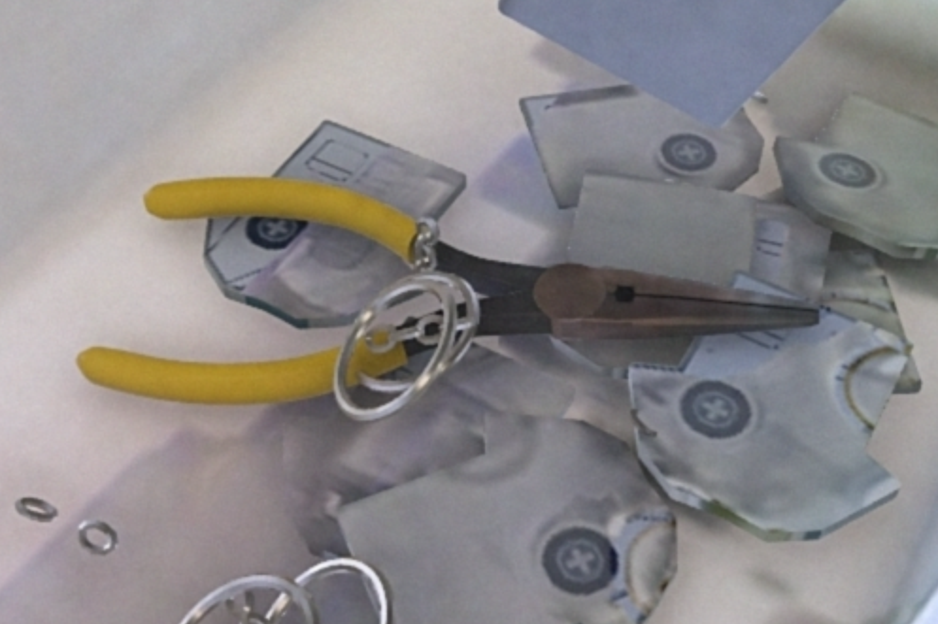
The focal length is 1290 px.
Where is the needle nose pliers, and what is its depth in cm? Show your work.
Position in the image: (663, 304)
Opposite edges: (618, 341), (629, 269)
Size in the image = √((629 - 618)² + (341 - 269)²) = 73 px
Physical size ≈ 1.4 cm
Depth = focal length · physical size / size in the image = 1290 · 1.4 / 73 = 24.7 cm
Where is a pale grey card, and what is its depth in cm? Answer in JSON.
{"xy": [791, 472], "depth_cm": 21.5}
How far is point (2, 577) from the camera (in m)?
0.21
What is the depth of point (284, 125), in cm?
28.5
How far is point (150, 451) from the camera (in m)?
0.23
